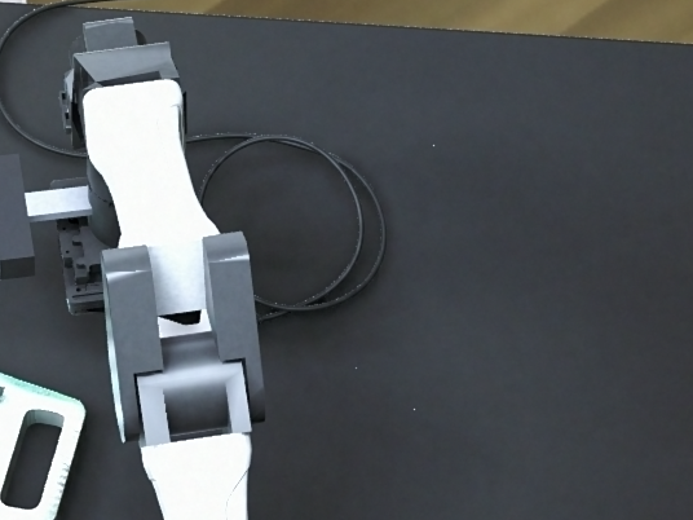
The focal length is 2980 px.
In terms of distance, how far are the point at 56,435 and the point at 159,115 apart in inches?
14.21

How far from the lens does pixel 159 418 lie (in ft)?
6.04

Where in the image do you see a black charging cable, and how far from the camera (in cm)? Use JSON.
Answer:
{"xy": [305, 304], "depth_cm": 229.0}

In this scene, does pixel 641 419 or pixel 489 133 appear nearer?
pixel 641 419

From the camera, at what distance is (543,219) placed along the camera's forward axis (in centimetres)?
236.1

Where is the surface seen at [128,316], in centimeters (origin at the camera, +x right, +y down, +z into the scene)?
(-13.4, 3.5, 182.8)

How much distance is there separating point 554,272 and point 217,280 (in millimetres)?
551

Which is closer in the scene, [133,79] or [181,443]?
[181,443]

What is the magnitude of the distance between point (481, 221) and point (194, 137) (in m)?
0.24

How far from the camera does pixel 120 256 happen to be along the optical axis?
6.003 ft

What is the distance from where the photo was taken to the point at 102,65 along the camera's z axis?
200.6cm

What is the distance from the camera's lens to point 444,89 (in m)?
2.44

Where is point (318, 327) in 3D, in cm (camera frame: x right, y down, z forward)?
(-2.1, 5.2, 228.9)

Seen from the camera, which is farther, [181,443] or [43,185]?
[43,185]

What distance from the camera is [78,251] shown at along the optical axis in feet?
7.03

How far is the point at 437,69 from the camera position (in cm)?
245.2

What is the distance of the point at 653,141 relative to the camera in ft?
7.92

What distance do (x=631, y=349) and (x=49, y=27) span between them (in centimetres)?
56.2
